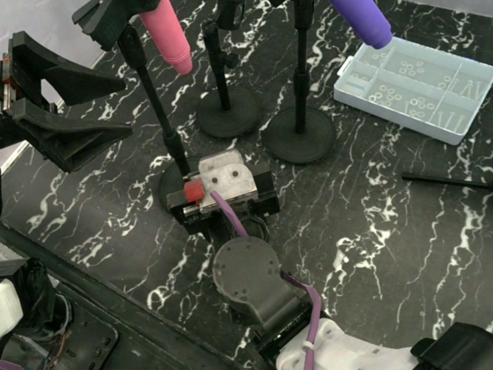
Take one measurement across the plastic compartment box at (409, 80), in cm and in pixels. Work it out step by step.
Physical size ~ 21.9 cm
Edge pixels: (348, 57), (479, 108)
Size in the image = sqrt((479 - 348)**2 + (108 - 57)**2) = 141 px
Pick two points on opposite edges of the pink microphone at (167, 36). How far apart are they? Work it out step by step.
Physical size ~ 3.1 cm
Edge pixels: (155, 43), (182, 29)
Size in the image = sqrt((182 - 155)**2 + (43 - 29)**2) = 30 px
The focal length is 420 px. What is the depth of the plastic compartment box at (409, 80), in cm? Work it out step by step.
Distance from the camera = focal length * physical size / size in the image = 420 * 21.9 / 141 = 65.2 cm
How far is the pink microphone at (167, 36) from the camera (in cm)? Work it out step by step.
Distance from the camera = focal length * physical size / size in the image = 420 * 3.1 / 30 = 43.4 cm
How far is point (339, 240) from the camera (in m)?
0.579
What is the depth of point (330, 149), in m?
0.639
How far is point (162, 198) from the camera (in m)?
0.649
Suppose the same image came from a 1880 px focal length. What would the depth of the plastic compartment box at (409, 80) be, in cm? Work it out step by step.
Distance from the camera = focal length * physical size / size in the image = 1880 * 21.9 / 141 = 292.0 cm
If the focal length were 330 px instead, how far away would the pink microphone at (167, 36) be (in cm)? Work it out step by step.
Distance from the camera = focal length * physical size / size in the image = 330 * 3.1 / 30 = 34.1 cm
